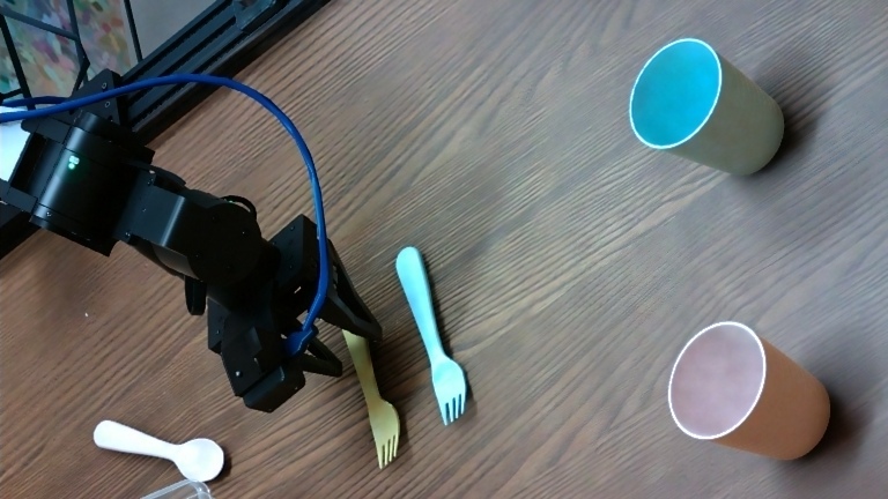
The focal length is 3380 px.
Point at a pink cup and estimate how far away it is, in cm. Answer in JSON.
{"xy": [782, 423], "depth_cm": 208.0}
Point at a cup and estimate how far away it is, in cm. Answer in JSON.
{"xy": [732, 127], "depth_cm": 217.9}
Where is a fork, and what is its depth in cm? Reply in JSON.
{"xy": [422, 304], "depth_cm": 239.6}
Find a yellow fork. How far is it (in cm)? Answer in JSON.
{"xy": [386, 418], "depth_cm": 239.3}
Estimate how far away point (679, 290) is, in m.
2.246
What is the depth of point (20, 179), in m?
2.300
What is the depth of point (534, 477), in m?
2.280
